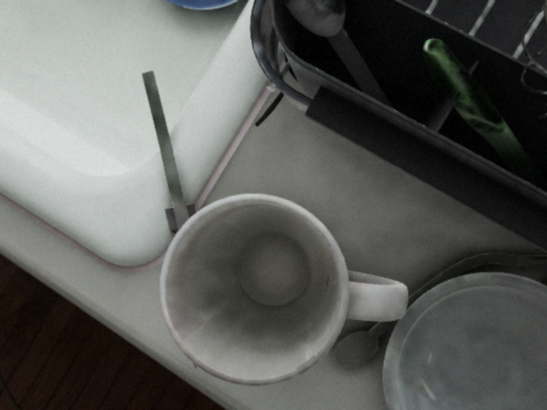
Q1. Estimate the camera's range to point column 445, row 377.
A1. 417 mm

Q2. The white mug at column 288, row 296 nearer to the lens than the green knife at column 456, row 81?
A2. Nope

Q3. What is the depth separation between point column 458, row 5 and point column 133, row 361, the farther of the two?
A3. 934 mm

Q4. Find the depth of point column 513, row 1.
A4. 416 mm

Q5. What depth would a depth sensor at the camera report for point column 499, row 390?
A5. 414 mm

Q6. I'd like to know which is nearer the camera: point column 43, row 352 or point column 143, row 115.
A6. Point column 143, row 115

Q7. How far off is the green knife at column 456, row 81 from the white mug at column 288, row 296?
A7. 212 mm

